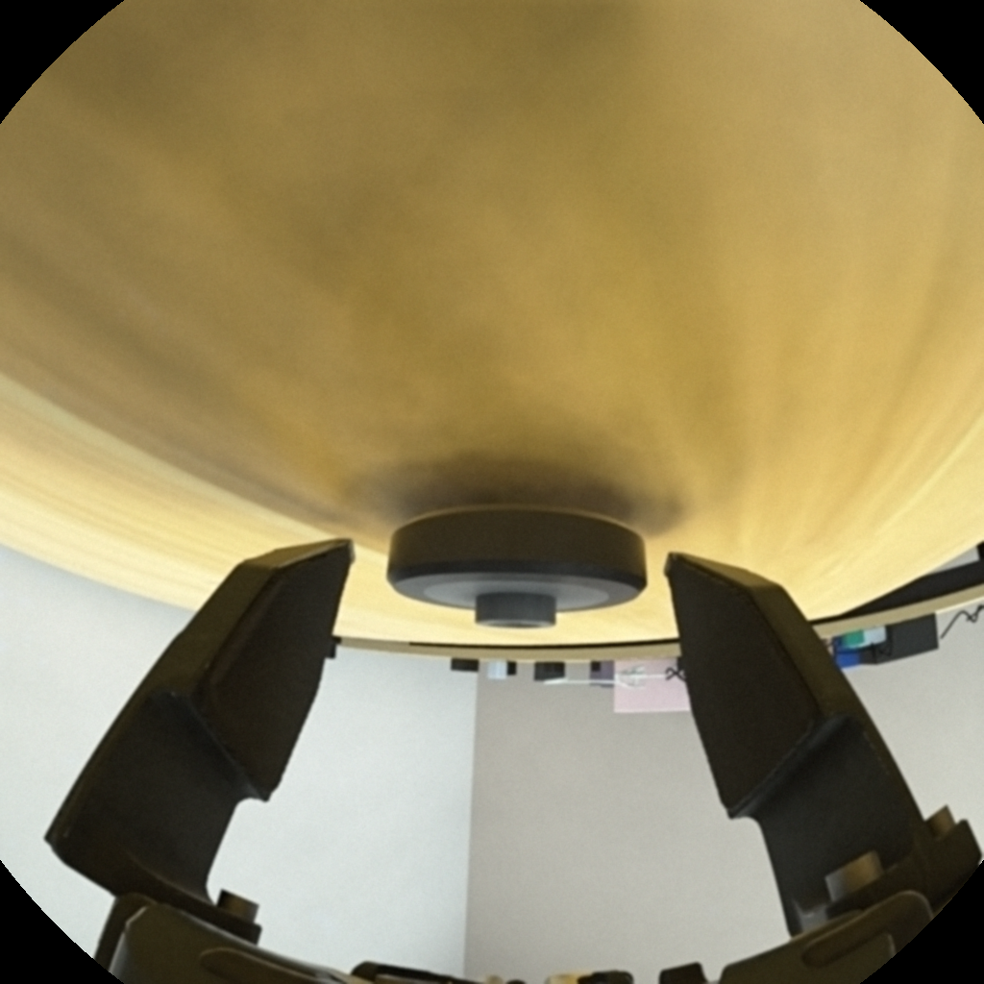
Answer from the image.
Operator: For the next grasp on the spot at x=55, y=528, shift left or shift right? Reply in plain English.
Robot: To center on the spot at x=55, y=528, the arm must translate left.
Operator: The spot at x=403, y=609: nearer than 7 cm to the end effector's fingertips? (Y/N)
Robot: N.
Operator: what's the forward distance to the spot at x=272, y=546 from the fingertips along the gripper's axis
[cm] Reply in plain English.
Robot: Ignoring sideways offset, the spot at x=272, y=546 is ahead of the fingertips along the gripper's pointing direction by 2.3 cm.
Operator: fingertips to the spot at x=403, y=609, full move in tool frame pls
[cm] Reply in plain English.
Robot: In the gripper frame, the offset from the fingertips to the spot at x=403, y=609 is 6.1 cm to the left, 11.5 cm down and 10.9 cm forward.
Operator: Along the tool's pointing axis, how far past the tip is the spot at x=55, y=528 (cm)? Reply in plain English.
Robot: Projected onto the approach axis, the distance from the fingertips to the spot at x=55, y=528 comes to 4.0 cm.
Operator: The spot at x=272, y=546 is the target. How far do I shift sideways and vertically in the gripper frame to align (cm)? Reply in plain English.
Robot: To line the gripper up with the spot at x=272, y=546 in its own frame, it should move 7.2 cm to the left and 1.6 cm down.
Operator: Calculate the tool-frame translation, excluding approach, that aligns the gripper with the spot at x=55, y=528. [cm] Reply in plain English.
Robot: The alignment correction needed for the spot at x=55, y=528 in the gripper's frame is 25.4 cm to the left and 3.3 cm down.
